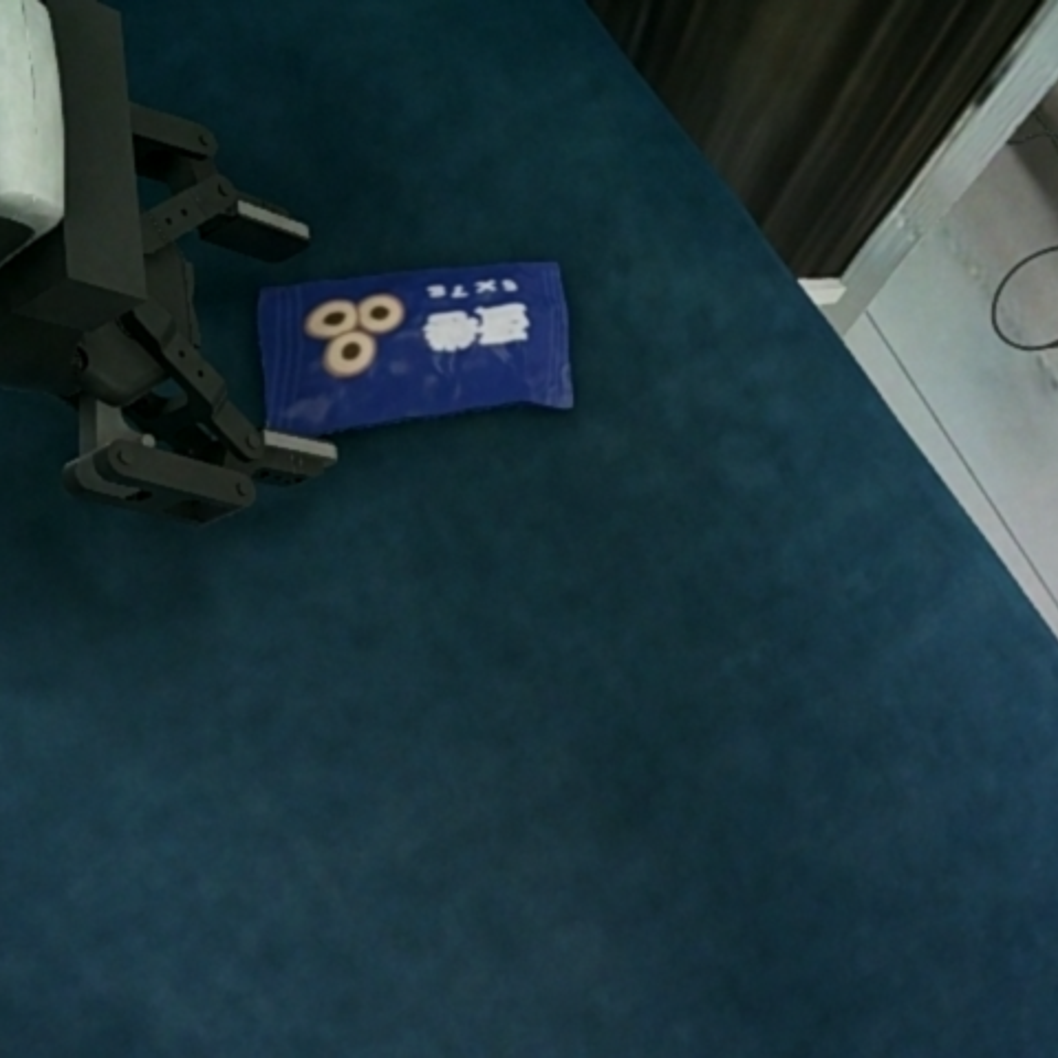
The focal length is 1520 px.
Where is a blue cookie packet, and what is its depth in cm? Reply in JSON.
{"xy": [468, 344], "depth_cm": 60.2}
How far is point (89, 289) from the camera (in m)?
0.401
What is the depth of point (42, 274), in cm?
39.9
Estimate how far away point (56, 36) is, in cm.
41.3
